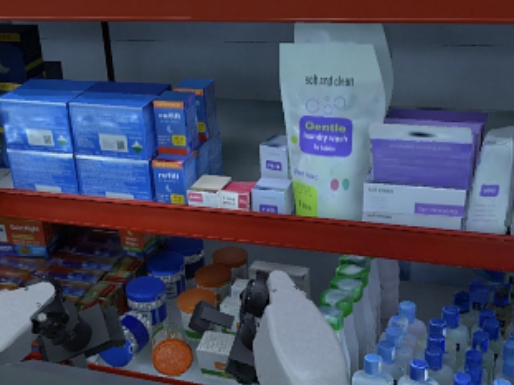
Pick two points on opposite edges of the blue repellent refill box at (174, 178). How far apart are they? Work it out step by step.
Real size ~ 7.2 cm
Endpoints: (172, 155), (177, 204)
Size in pixels = sqrt((177 - 172)**2 + (204 - 155)**2) = 49 px
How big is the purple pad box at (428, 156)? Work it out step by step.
Real size ~ 12.3 cm
Endpoints: (370, 152), (472, 159)
Size in pixels = sqrt((472 - 370)**2 + (159 - 152)**2) = 102 px
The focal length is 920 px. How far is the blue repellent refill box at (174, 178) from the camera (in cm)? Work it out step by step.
Depth = focal length * real size / size in pixels = 920 * 7.2 / 49 = 135.2 cm
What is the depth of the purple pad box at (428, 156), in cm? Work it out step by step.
Depth = focal length * real size / size in pixels = 920 * 12.3 / 102 = 110.9 cm
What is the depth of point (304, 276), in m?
1.620
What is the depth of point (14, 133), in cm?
140.8
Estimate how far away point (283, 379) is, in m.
1.150
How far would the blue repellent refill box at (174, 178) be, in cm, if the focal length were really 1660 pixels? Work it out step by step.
Depth = focal length * real size / size in pixels = 1660 * 7.2 / 49 = 243.9 cm
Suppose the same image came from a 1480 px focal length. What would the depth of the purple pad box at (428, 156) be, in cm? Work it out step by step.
Depth = focal length * real size / size in pixels = 1480 * 12.3 / 102 = 178.5 cm
